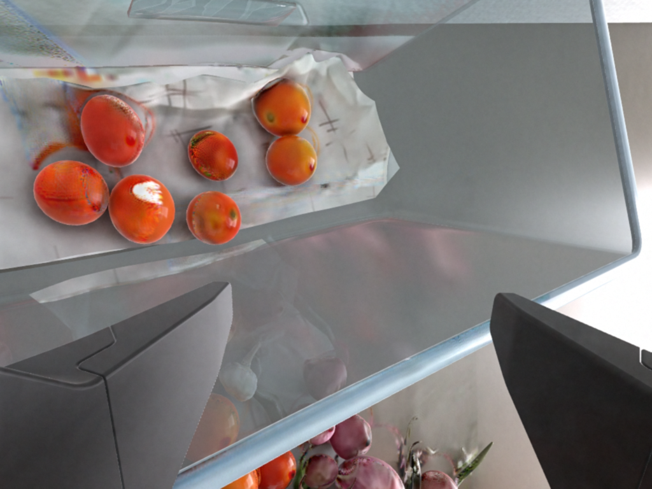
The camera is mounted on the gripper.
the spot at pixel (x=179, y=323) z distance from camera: 0.080 m
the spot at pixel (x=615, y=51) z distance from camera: 0.939 m
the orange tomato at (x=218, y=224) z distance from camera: 0.382 m
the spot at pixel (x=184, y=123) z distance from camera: 0.408 m
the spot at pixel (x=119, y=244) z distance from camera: 0.372 m
